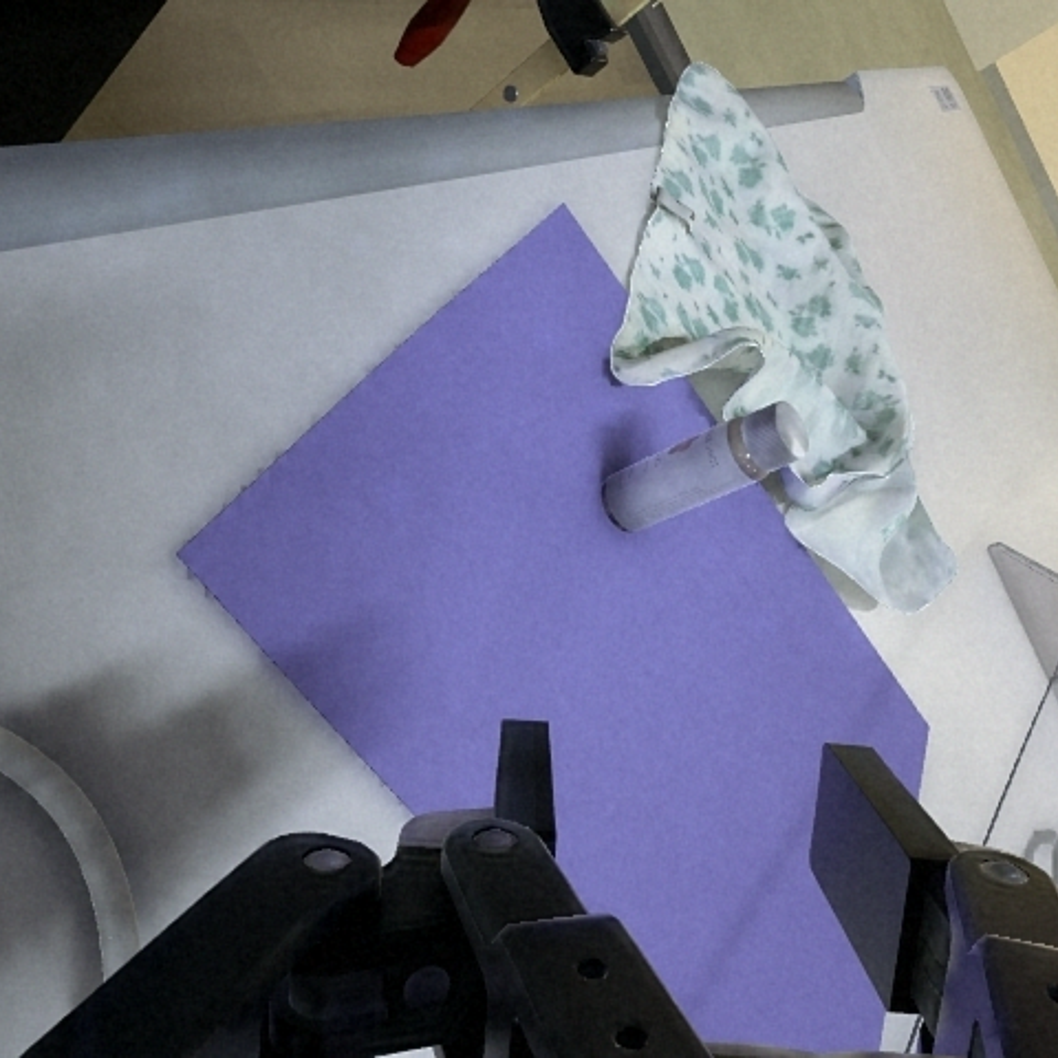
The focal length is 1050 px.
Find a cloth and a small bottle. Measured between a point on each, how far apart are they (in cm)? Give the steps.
Cloth: at (796, 305), depth ≈ 57.6 cm
Small bottle: at (649, 488), depth ≈ 38.1 cm
Difference in the image plane ≈ 15.0 cm
Depth difference = 57.6 - 38.1 = 19.5 cm
Total distance = √(difference in the image plane² + depth difference²) = √(15.0² + 19.5²) = 24.6 cm
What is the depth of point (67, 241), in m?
0.272
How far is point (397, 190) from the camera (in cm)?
37.6
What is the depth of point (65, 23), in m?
0.430
